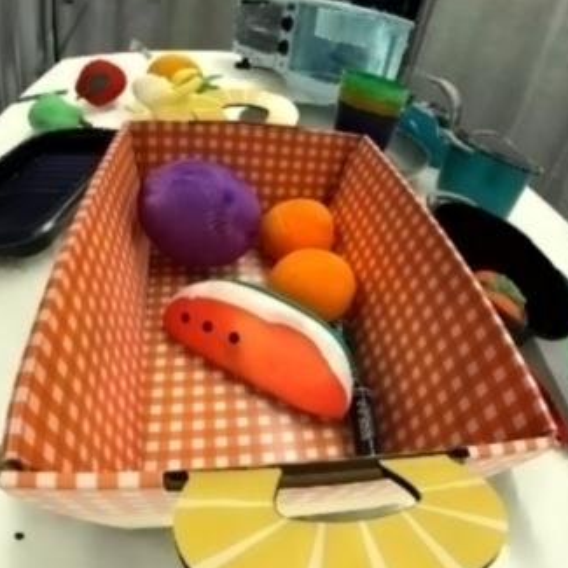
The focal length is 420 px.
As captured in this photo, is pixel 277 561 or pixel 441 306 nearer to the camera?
pixel 277 561

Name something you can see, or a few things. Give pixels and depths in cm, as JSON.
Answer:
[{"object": "black roasting pan", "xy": [48, 182], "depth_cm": 38.9}, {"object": "watermelon slice plush", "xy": [236, 317], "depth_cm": 22.1}, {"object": "purple plush", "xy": [207, 215], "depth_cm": 24.0}]

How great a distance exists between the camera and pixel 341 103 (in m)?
0.441

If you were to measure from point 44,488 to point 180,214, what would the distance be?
179 mm

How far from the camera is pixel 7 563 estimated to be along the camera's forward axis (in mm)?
127

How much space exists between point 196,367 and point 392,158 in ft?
1.489

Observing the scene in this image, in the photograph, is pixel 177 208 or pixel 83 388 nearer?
pixel 83 388

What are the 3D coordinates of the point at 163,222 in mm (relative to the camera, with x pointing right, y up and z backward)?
(-70, 38, -236)

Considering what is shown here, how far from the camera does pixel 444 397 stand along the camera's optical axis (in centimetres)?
17.0

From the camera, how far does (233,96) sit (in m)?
0.301

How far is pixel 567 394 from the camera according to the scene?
17.4 centimetres

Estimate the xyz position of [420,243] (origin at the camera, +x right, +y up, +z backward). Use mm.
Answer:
(72, 23, -216)

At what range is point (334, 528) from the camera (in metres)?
0.073

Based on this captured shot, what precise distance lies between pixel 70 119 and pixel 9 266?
0.314 metres

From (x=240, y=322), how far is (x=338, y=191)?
5.94 inches

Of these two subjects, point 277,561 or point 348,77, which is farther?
point 348,77

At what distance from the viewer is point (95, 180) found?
0.631 ft

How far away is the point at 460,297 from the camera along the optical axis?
179mm
